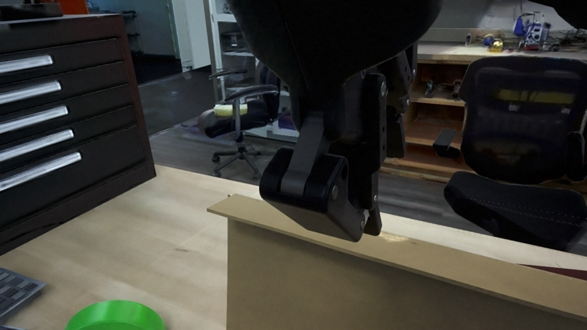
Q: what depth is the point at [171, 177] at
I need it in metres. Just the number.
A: 1.050
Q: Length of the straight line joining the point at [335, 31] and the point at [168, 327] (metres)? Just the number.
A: 0.584
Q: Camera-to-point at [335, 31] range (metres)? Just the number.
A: 0.110
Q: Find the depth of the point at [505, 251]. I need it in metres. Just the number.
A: 0.716
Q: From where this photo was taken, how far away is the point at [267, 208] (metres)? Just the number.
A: 0.336
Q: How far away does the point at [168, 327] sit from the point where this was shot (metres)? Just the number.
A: 0.580
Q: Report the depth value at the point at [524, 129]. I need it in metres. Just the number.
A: 1.584
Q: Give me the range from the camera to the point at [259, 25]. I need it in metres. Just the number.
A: 0.118
